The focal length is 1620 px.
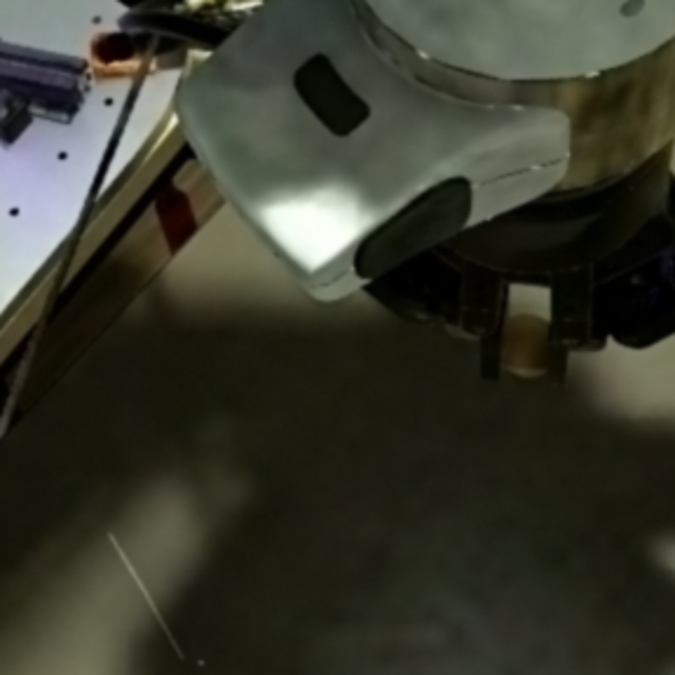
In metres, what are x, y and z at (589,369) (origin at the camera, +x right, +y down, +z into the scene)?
(0.107, 0.014, 0.692)

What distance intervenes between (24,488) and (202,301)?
0.115m

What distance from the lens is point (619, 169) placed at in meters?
0.389

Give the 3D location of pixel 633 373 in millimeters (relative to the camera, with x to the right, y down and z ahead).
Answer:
(125, 16, 689)

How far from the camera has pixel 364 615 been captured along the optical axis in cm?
64.8

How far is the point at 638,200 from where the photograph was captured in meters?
0.427

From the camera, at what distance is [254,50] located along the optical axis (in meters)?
0.384

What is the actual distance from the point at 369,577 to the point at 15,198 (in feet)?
0.988

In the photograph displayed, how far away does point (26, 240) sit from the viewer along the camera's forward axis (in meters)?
0.817

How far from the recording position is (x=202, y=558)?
66.6cm

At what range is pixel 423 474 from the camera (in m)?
0.675

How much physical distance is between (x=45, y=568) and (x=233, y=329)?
0.134m

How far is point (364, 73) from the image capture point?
0.372m

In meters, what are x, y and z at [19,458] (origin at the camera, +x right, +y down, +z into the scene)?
(-0.137, 0.052, 0.695)

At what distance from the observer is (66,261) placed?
2.632 feet

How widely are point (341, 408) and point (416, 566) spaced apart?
79mm
